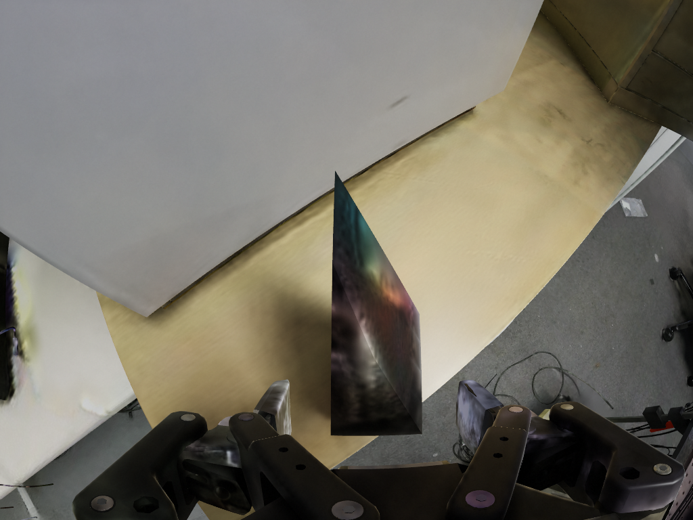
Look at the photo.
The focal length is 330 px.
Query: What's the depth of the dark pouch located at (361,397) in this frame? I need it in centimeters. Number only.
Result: 12.7
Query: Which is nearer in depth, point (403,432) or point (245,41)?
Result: point (245,41)
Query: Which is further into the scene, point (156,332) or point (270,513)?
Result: point (156,332)
